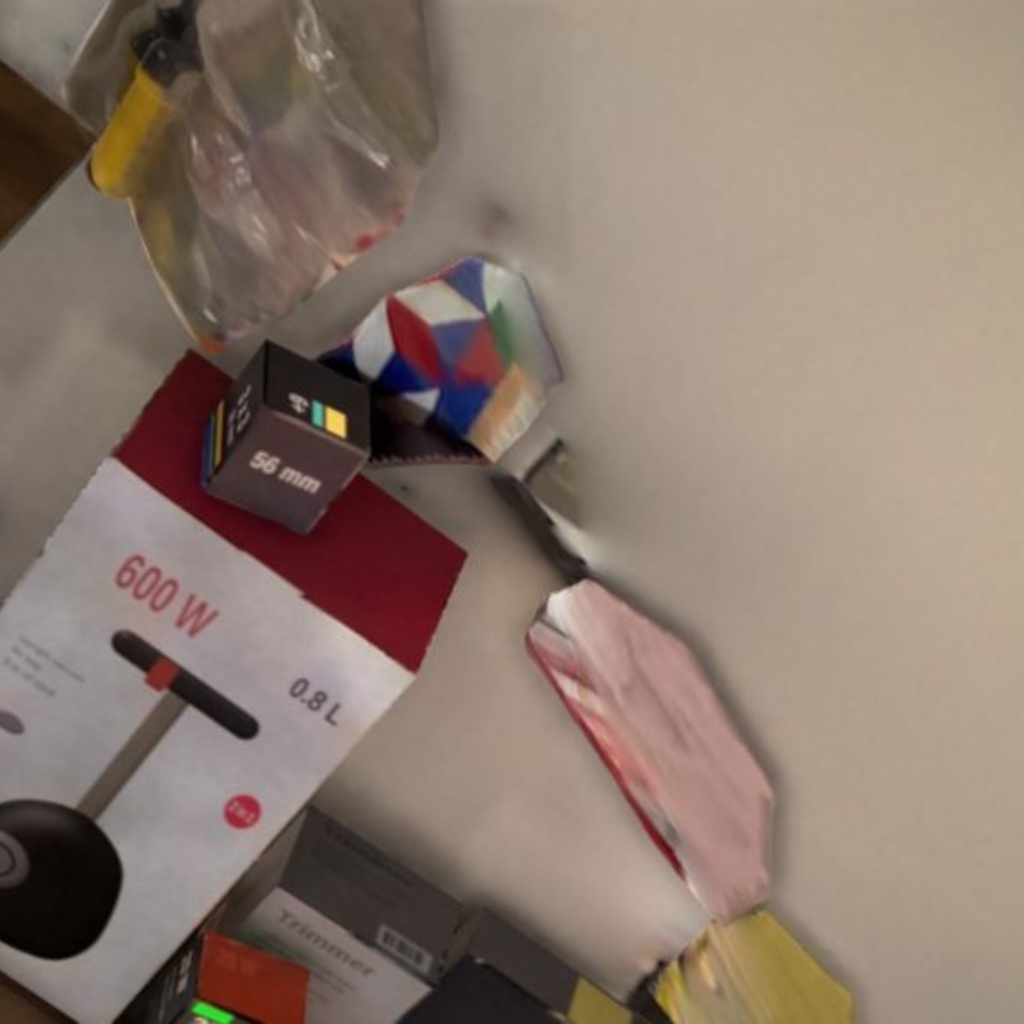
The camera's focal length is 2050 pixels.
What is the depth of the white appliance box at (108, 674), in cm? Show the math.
True size ≈ 19.1 cm
Endpoints: (6, 599), (297, 812)
Size in pixels = √((297 - 6)² + (812 - 599)²) = 361 px
Depth = focal length · true size / size in pixels = 2050 · 19.1 / 361 = 108.5 cm
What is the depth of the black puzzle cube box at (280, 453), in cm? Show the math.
True size ≈ 8.3 cm
Endpoints: (252, 512), (322, 366)
Size in pixels = √((322 - 252)² + (512 - 366)²) = 162 px
Depth = focal length · true size / size in pixels = 2050 · 8.3 / 162 = 105.0 cm
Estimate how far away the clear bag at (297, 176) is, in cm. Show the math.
True size ≈ 17.3 cm
Endpoints: (87, 176), (421, 176)
Size in pixels = 421 - 87 = 334 px
Depth = focal length · true size / size in pixels = 2050 · 17.3 / 334 = 106.2 cm
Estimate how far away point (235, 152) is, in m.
1.03
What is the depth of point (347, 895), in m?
1.21
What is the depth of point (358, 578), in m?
1.07
